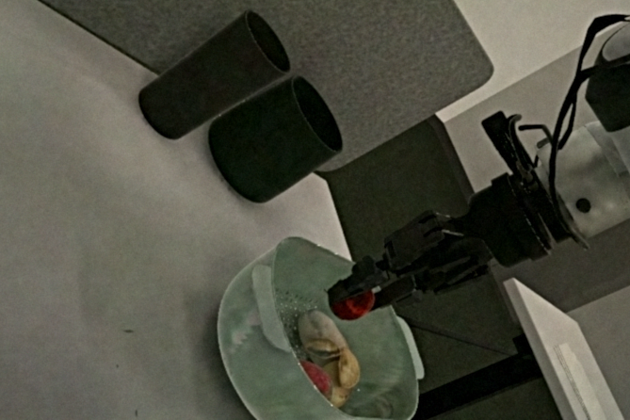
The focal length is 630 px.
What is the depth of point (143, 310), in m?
0.522
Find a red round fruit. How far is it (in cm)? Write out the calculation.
Position in the image: (350, 313)
Opposite edges: (330, 310), (372, 303)
Apparent size = sqrt((372 - 330)**2 + (310 - 303)**2) = 43 px
True size ~ 4.1 cm
Distance from the camera = focal length * true size / apparent size = 630 * 4.1 / 43 = 60.1 cm
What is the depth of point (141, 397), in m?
0.475
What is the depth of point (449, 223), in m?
0.551
